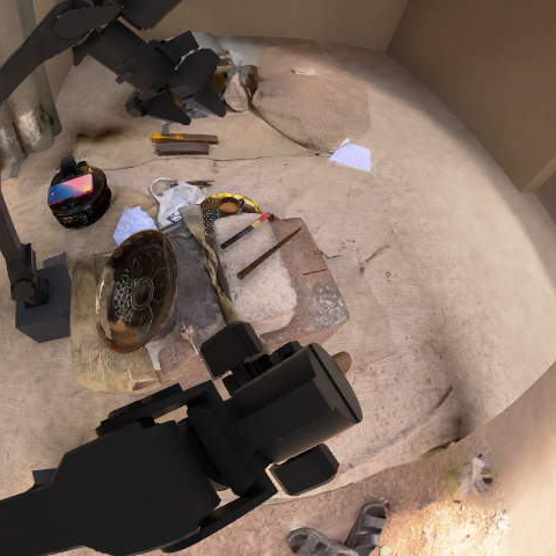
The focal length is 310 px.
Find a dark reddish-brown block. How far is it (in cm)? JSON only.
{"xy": [163, 152], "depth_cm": 103.0}
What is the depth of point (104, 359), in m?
0.410
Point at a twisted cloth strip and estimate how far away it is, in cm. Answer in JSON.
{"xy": [227, 313], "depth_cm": 44.2}
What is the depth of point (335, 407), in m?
0.149
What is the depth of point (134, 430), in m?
0.120
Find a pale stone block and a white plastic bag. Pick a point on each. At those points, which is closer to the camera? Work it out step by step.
Pale stone block: pixel (271, 300), depth: about 46.4 cm
White plastic bag: pixel (190, 195), depth: about 92.9 cm
Compare the depths: 46.4 < 92.9
Closer to the camera: pale stone block
